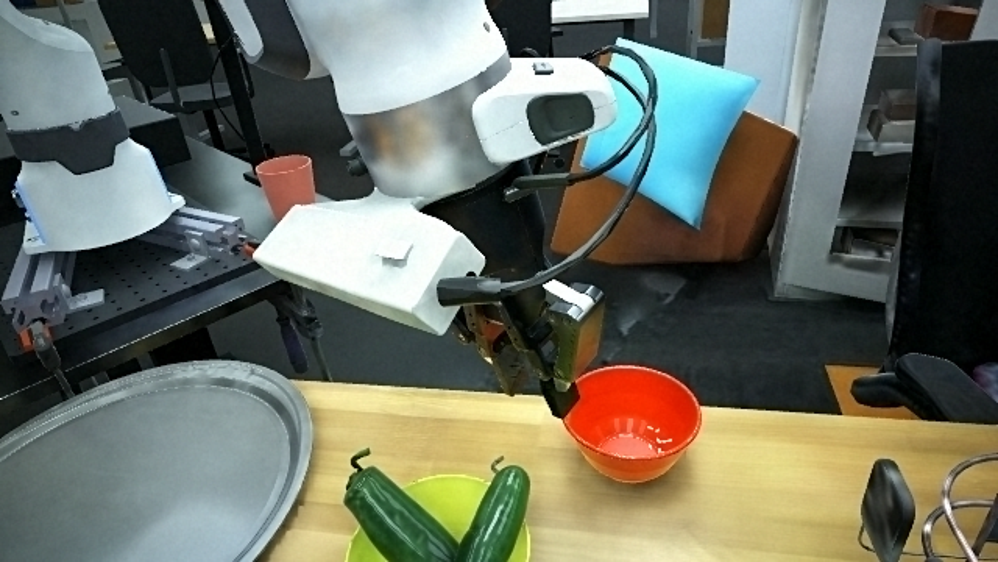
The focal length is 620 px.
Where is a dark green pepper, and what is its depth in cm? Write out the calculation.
Location: (506, 501)
Opposite edges: (477, 508), (522, 526)
Span in the image = sqrt((522 - 477)^2 + (526 - 508)^2) = 48 px
True span ≈ 3.1 cm
Depth = focal length * true span / span in the image = 620 * 3.1 / 48 = 40.0 cm
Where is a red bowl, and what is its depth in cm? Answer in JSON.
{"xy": [644, 444], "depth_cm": 52.8}
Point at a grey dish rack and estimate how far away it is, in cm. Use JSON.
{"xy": [889, 498], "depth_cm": 31.9}
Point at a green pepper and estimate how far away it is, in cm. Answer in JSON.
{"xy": [390, 506], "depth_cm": 40.6}
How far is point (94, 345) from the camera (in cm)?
67.9
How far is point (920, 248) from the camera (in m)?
0.79
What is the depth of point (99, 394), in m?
0.64
